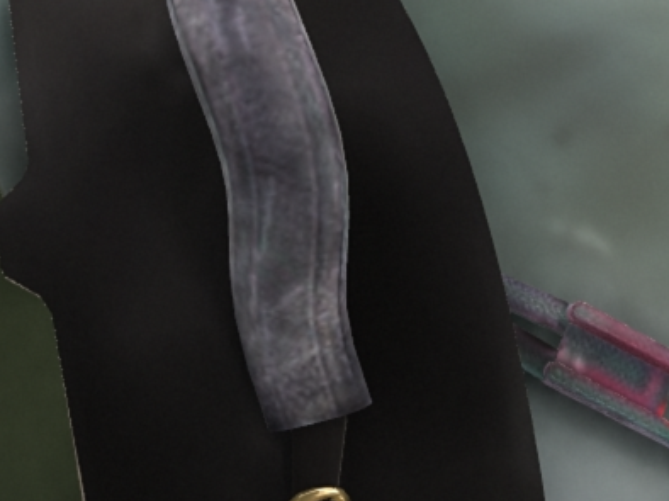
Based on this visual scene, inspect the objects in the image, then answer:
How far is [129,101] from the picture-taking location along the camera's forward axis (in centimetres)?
26.2

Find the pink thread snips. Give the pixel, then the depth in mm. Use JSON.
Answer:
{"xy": [640, 384], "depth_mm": 293}

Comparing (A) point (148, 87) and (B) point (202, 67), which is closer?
(B) point (202, 67)

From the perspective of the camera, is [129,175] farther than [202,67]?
Yes

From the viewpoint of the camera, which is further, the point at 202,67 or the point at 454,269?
the point at 454,269

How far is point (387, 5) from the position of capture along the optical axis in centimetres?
29.1

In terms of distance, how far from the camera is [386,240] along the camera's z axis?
252 mm

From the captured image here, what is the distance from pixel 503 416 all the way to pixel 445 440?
0.016m

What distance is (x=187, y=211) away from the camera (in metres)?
0.244

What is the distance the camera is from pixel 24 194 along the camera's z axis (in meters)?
0.245

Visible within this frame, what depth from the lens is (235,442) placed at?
0.774 feet

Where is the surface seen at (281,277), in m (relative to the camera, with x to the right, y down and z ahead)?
(-0.013, 0.006, 0.221)

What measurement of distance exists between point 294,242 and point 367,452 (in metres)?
0.064

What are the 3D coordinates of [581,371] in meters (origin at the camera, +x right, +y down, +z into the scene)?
(0.075, 0.037, 0.292)

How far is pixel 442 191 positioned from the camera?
26.0cm

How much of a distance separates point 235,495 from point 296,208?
3.00 inches

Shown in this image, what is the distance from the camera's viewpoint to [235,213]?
215 mm

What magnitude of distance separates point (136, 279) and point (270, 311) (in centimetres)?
3.7
